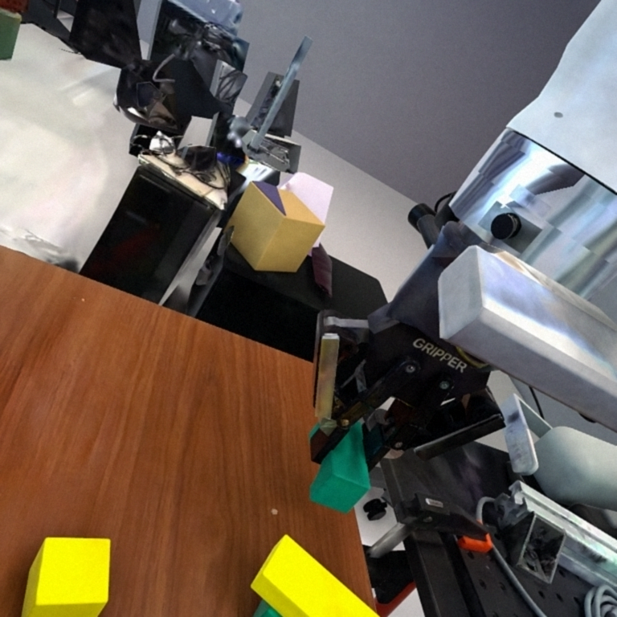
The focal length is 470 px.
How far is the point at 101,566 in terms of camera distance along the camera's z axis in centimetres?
21.7

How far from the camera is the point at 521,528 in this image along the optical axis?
17.99 inches

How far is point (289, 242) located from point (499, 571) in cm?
106.1

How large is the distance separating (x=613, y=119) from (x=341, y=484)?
0.788 feet

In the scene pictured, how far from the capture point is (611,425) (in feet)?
0.618

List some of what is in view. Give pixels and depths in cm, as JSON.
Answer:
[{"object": "black computer", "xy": [195, 183], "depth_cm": 132.8}]

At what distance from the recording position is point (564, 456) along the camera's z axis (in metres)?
0.580

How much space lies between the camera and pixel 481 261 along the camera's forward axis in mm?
174

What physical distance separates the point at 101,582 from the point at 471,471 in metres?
0.451

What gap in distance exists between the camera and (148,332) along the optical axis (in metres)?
0.404

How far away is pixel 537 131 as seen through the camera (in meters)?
0.210

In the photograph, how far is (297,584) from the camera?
245 millimetres

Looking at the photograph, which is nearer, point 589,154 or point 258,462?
point 589,154

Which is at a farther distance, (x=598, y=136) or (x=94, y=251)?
(x=94, y=251)

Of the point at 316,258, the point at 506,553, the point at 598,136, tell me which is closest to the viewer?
the point at 598,136

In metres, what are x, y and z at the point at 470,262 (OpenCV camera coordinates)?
(0.059, -0.017, 0.174)

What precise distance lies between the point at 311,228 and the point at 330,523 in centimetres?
111.2

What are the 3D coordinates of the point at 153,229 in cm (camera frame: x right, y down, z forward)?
(-42.5, -21.8, 130.6)
